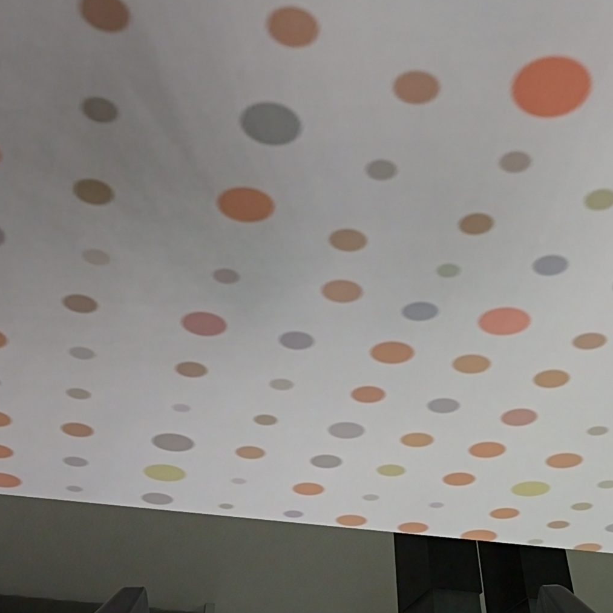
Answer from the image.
Prompt: Where along the depth axis is the surface at (399, 340), counting from the camera, in centimeters? Digits only.
Response: 14.8

Prompt: What's the z-distance of the surface at (417, 152) from the camera, in centimeters? Digits only.
Response: 11.2

Prompt: If you measured straight from the surface at (350, 288) to the surface at (399, 340) with a ruler, what would you get, in centimeters? Digits only.
Response: 1.8

Prompt: Taking 7 centimetres as the threshold, is the surface at (117, 594) beyond it from the camera? True or false?
Response: true

Prompt: Estimate the real-world distance between the surface at (610, 500) and the surface at (417, 152). Report lengths in centimeters. Digits only.
Response: 13.0

Prompt: Estimate the real-world distance between the surface at (117, 594) and the surface at (151, 283). Report lengths in centimeters. Digits only.
Response: 5.4

